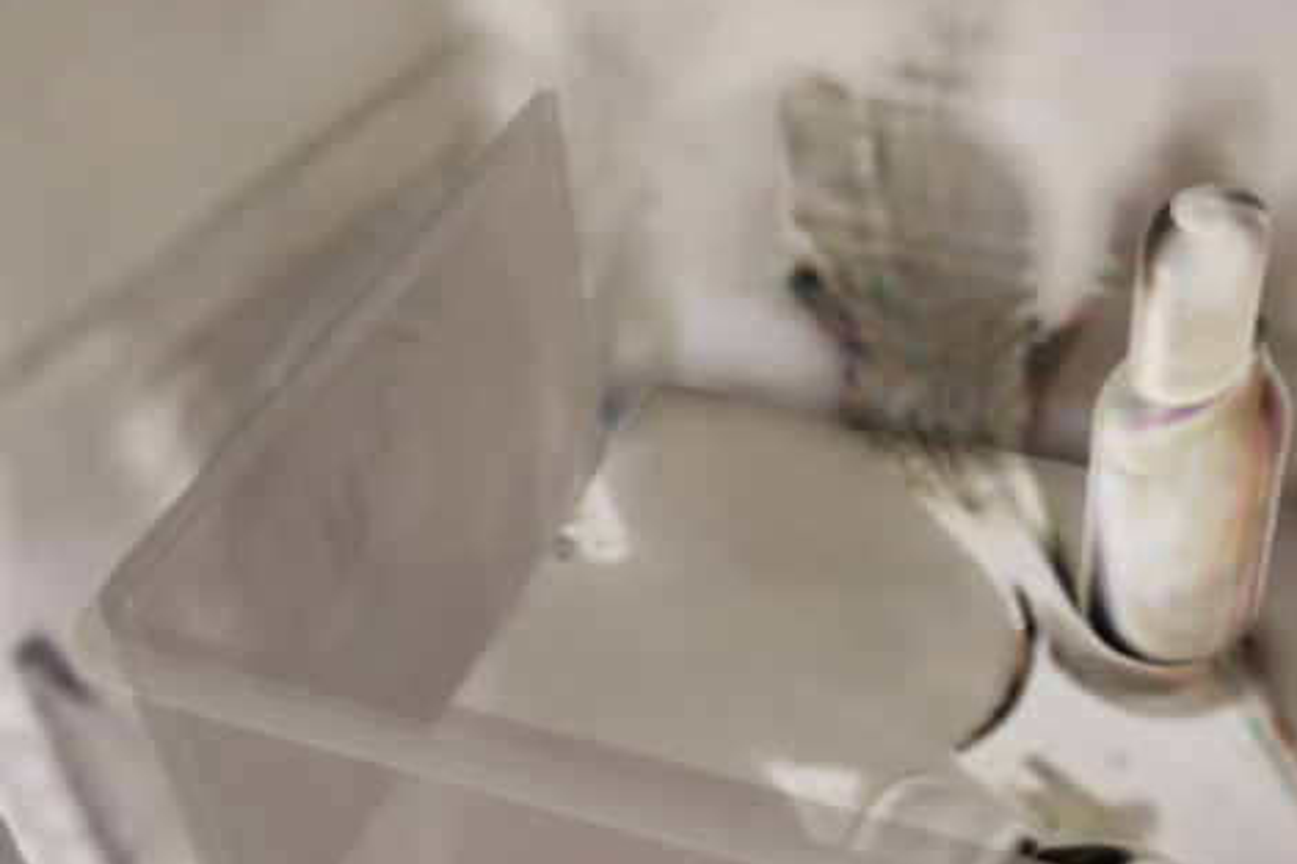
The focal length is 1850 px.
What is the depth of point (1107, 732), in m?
0.233
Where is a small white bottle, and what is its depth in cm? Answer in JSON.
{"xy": [1138, 597], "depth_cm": 23.4}
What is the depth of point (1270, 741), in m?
0.232
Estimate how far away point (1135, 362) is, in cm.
21.1
